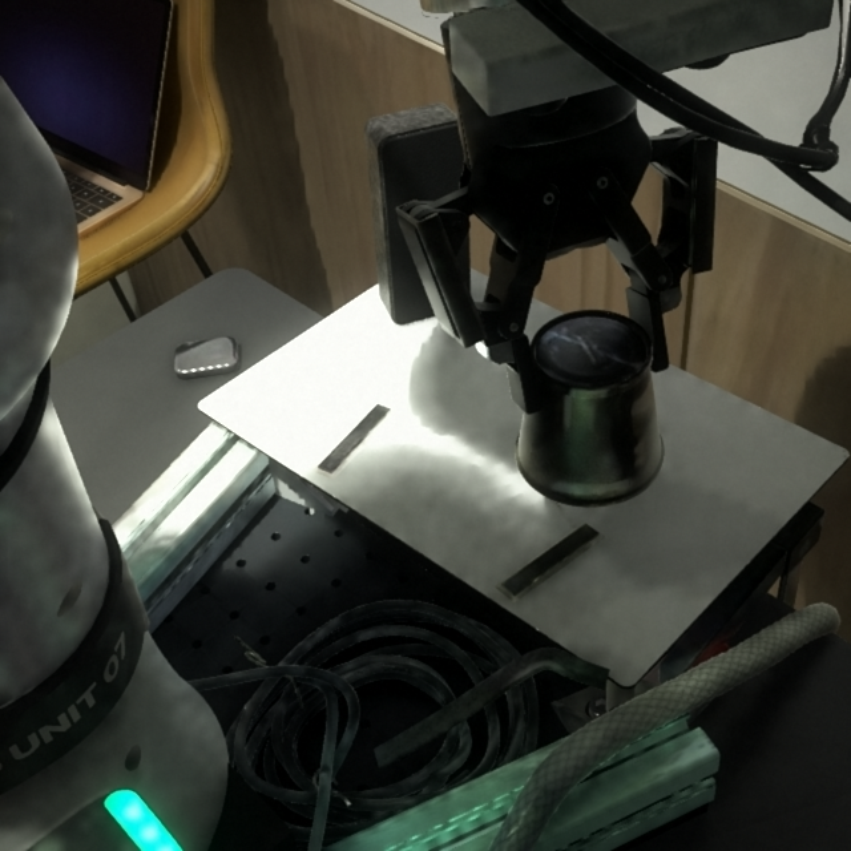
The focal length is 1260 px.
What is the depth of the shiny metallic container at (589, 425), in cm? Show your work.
True size ≈ 9.2 cm
Edge pixels: (589, 310), (589, 507)
Size in the image = 507 - 310 = 197 px
Depth = focal length · true size / size in the image = 1260 · 9.2 / 197 = 58.8 cm
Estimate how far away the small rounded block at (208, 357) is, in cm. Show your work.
True size ≈ 4.2 cm
Edge pixels: (174, 362), (237, 353)
Size in the image = √((237 - 174)² + (362 - 353)²) = 64 px
Depth = focal length · true size / size in the image = 1260 · 4.2 / 64 = 82.7 cm
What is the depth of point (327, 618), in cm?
66.4
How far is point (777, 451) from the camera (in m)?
0.668
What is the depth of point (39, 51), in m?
1.386
